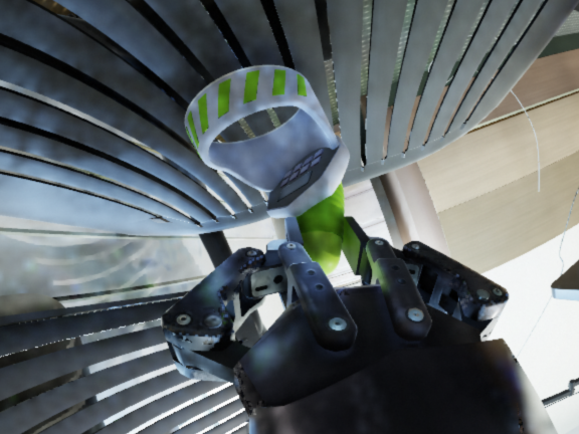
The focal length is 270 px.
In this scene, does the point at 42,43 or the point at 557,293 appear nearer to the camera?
the point at 42,43

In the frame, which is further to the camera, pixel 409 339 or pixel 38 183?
pixel 38 183

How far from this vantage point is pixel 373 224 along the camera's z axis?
3.544 feet

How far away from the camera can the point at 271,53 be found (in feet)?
0.452

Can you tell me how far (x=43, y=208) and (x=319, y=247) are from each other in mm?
242

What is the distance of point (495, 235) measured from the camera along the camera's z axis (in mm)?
780

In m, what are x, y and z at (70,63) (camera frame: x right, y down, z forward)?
(-0.100, -0.073, 0.082)

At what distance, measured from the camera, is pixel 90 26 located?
0.100 metres

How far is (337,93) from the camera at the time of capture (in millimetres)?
192

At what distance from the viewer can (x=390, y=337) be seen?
74mm

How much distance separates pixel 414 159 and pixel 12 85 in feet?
1.757

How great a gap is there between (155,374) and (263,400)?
490 millimetres

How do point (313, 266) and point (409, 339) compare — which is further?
point (313, 266)

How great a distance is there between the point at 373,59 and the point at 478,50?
8.4 cm

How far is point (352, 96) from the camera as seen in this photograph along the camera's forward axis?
0.196 metres

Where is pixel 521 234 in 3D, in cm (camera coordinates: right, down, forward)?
(85.7, 6.0, 74.1)

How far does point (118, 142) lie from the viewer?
15.7cm
